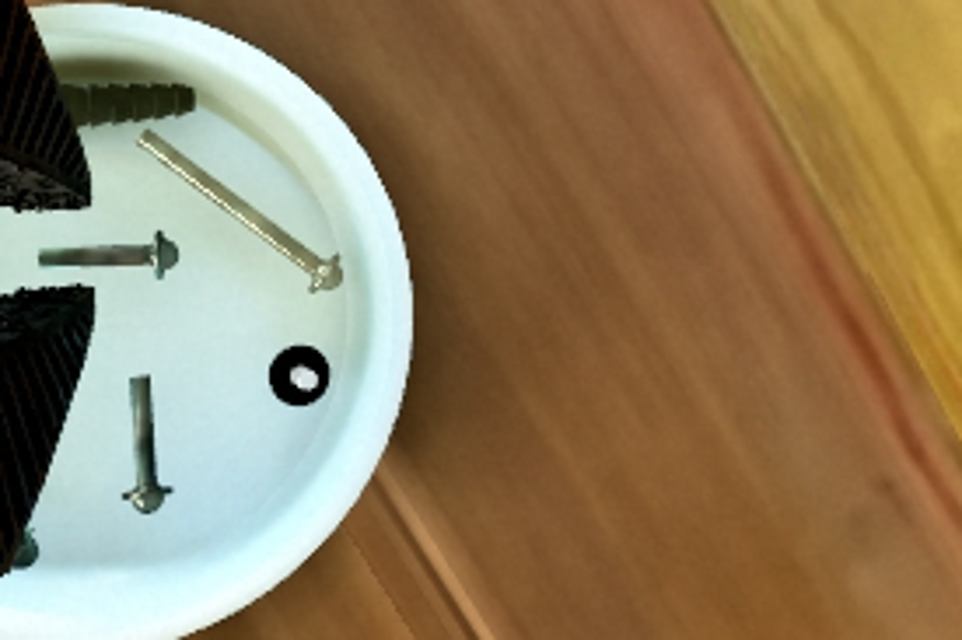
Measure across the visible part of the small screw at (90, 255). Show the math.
Physical span ≈ 2.2 cm
Opposite edges: (38, 255), (177, 255)
Apparent span = 177 − 38 = 139 px
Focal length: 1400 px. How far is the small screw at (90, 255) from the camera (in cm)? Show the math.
Depth = focal length × physical span / apparent span = 1400 × 2.2 / 139 = 22.2 cm
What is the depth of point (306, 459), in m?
0.244
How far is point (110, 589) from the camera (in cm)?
23.1
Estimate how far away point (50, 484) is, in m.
0.232
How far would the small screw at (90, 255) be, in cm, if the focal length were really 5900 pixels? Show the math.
Depth = focal length × physical span / apparent span = 5900 × 2.2 / 139 = 93.4 cm
